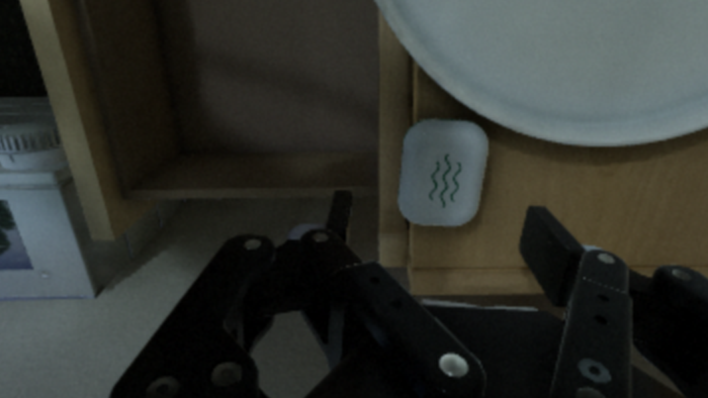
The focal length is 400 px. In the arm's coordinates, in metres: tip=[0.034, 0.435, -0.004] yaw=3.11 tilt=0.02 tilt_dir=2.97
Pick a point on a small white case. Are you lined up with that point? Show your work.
Small white case: at (443, 173)
Spot straight below the gripper: (423, 178)
Offset right in the image ≈ 0.010 m
Offset up in the image ≈ 0.003 m
Image right, in the arm's axes = (cos(yaw), sin(yaw)) = (cos(3.11), sin(3.11)) = (-1.000, 0.032)
Image up, in the arm's axes = (-sin(yaw), cos(yaw)) = (-0.032, -1.000)
Move = offset right × image right + offset up × image up = 0.010 × (-1.000, 0.032) + 0.003 × (-0.032, -1.000) = (-0.010, -0.003) m
New position = tip + move = (0.034, 0.435) + (-0.010, -0.003) = (0.024, 0.432) m
Length of the move = √((-0.010)² + (-0.003)²) = 0.010 m
Lined up (within 0.02 m)? 0.010 < 0.02, so yes
